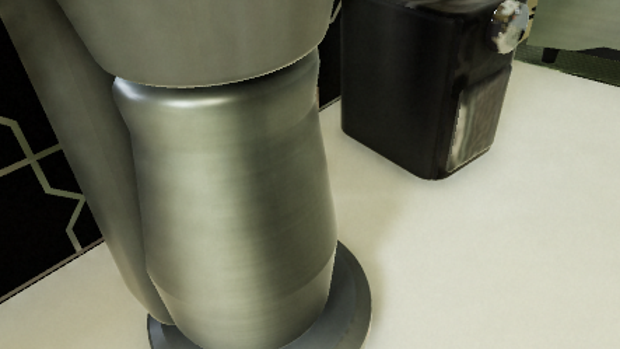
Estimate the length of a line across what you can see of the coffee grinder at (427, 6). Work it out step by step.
Real size ≈ 16.3 cm
Edge pixels: (341, 6), (528, 8)
Size in pixels = sqrt((528 - 341)^2 + (8 - 6)^2) = 187 px
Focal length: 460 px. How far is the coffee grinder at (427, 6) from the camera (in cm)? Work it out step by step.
Depth = focal length * real size / size in pixels = 460 * 16.3 / 187 = 40.1 cm
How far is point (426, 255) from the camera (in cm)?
39.0
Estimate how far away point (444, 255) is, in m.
0.389
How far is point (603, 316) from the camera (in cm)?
33.5
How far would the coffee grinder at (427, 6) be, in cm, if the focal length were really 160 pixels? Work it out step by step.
Depth = focal length * real size / size in pixels = 160 * 16.3 / 187 = 13.9 cm
